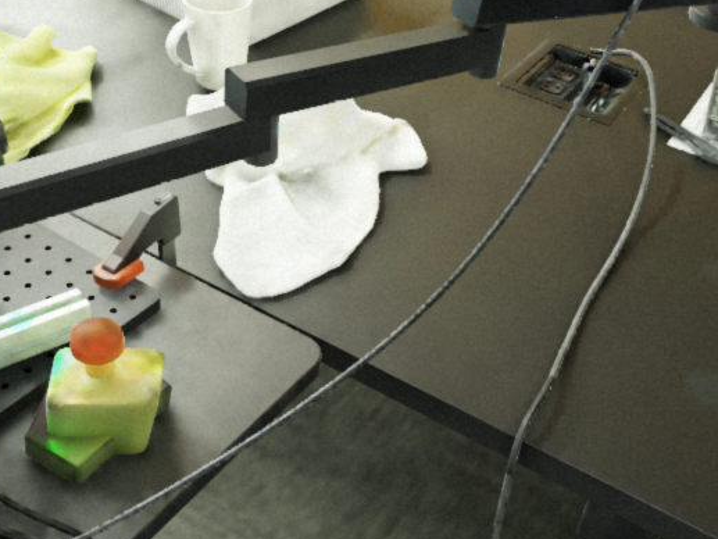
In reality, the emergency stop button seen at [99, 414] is 3.2 inches wide.
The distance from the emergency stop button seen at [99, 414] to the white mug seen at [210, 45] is 24.3 inches.
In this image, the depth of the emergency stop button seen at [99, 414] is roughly 28.8 inches.
